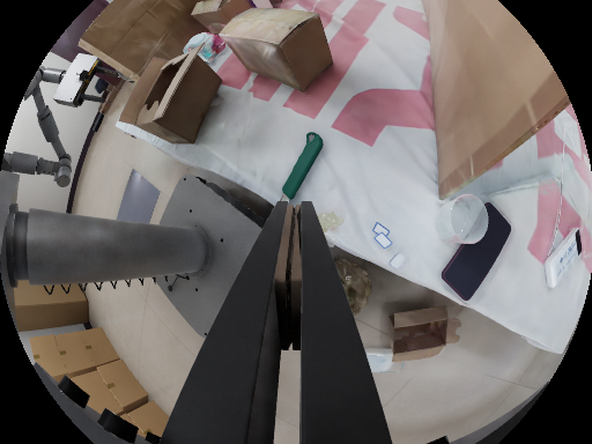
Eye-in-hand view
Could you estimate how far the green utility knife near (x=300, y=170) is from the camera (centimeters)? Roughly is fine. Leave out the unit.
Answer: 35
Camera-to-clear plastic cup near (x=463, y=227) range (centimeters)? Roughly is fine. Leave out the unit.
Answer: 27
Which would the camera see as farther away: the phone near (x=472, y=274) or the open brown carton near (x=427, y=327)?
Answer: open brown carton
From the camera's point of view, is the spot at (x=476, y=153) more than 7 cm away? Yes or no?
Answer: yes
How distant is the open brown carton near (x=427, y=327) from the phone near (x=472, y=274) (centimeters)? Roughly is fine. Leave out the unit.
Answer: 60
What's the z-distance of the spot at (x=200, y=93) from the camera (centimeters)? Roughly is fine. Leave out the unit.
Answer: 42
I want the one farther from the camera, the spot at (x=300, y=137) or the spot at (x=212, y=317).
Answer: spot at (x=212, y=317)
